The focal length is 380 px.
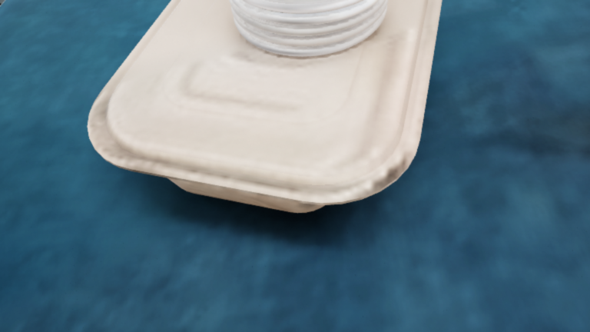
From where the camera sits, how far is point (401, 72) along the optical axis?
0.492 feet

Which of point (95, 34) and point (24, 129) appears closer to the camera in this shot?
point (24, 129)

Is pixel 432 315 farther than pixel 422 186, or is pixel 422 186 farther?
pixel 422 186

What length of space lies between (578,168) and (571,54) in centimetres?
8.4

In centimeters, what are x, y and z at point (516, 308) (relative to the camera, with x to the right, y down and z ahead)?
(8.3, 5.3, 14.1)

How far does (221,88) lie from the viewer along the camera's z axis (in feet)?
0.495

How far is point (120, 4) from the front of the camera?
292 mm

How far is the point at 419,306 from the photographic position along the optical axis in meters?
0.145

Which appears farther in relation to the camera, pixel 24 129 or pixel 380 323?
pixel 24 129

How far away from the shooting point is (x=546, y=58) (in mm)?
218

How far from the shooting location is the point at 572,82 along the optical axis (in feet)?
0.672

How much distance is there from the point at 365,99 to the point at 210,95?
0.197 feet

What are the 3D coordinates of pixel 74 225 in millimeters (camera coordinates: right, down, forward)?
(-104, 28, 179)

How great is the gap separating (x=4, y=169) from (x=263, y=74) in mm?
156

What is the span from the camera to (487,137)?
18.8cm

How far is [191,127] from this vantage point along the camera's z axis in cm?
14.2

